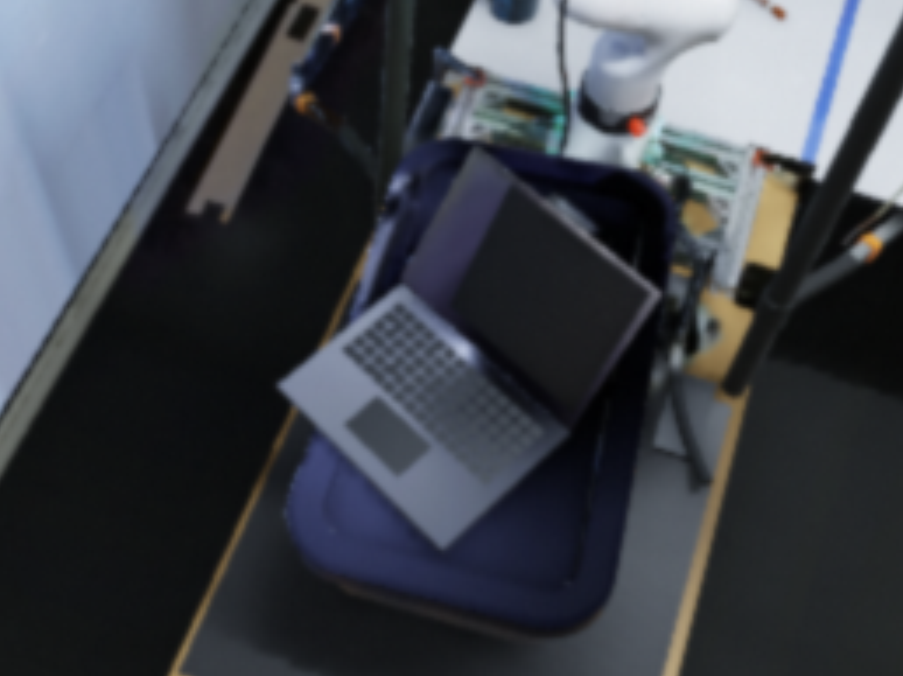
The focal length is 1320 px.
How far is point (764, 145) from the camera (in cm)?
216.7
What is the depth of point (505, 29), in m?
2.329
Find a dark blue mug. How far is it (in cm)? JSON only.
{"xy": [512, 1], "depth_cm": 228.4}
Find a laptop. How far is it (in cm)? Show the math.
Position in the image: (453, 411)
Edge pixels: (366, 479), (575, 224)
Apparent size = √((575 − 366)² + (479 − 224)²) = 330 px
Physical size ≈ 40.8 cm
Distance = focal length × physical size ÷ apparent size = 1320 × 40.8 ÷ 330 = 163.2 cm
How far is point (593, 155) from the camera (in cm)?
200.0
